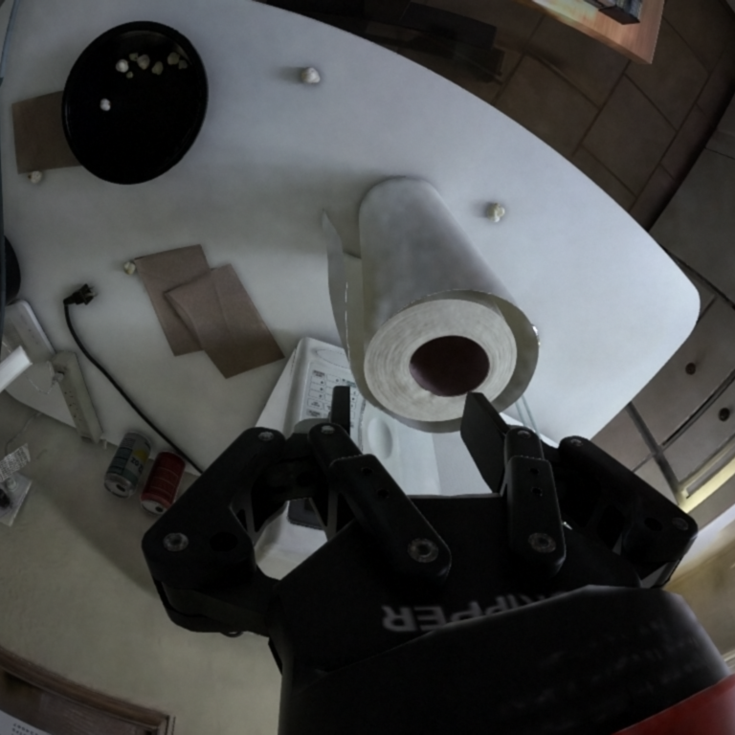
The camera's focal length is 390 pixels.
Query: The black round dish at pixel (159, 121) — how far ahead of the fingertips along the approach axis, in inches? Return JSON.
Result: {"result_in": 10.5}
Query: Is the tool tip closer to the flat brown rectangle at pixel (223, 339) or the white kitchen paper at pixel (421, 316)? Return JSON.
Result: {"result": "white kitchen paper"}
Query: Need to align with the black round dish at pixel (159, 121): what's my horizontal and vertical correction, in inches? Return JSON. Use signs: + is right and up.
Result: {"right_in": -9.3, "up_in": 8.7}
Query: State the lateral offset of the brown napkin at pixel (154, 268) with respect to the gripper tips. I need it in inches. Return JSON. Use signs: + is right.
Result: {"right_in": -11.0}
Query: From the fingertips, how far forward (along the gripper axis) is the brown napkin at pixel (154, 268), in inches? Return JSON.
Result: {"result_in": 13.0}
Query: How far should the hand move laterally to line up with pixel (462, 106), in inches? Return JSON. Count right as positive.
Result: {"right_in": 3.9}
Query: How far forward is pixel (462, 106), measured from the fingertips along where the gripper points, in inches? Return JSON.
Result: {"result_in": 10.3}
